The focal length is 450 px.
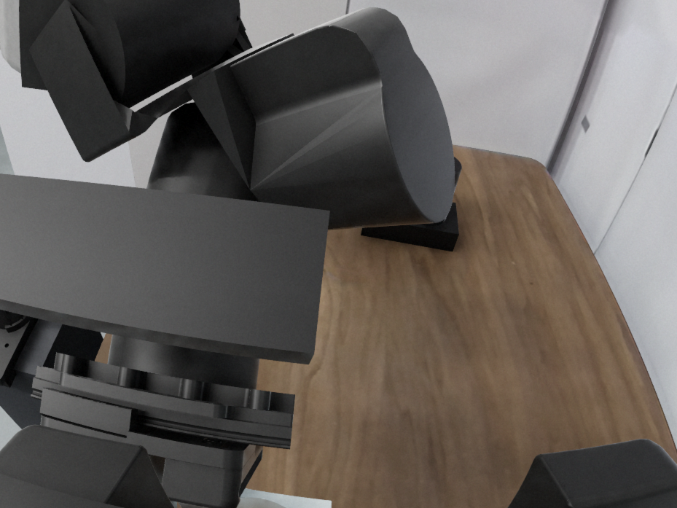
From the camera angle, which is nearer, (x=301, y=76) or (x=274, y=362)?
(x=301, y=76)

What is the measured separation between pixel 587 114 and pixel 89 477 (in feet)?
2.85

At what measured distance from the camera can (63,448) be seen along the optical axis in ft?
0.15

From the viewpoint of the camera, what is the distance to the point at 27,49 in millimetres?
135

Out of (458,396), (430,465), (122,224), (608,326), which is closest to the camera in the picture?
(122,224)

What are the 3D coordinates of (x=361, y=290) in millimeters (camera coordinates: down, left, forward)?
(39, -24, 487)

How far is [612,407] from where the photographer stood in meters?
0.40

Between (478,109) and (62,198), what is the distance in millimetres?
758

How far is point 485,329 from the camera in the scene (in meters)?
0.46

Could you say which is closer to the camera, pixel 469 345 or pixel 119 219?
pixel 119 219

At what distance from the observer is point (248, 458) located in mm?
128

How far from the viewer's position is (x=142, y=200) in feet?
0.25

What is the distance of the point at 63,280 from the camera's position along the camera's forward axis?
71 millimetres

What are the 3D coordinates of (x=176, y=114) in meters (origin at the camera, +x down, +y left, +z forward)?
(-0.056, 0.065, 0.169)

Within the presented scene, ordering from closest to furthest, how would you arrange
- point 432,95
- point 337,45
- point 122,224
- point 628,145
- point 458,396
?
point 122,224 < point 337,45 < point 432,95 < point 458,396 < point 628,145

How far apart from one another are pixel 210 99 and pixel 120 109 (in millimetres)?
32

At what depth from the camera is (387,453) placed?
1.156 feet

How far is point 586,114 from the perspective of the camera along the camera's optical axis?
713 mm

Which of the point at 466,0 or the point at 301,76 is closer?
the point at 301,76

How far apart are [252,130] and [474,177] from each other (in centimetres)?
60.9

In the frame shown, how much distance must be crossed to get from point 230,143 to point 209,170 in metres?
0.03

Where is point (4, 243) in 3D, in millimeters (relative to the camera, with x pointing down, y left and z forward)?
(-2, 64, 71)

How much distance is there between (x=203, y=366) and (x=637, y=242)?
0.61m
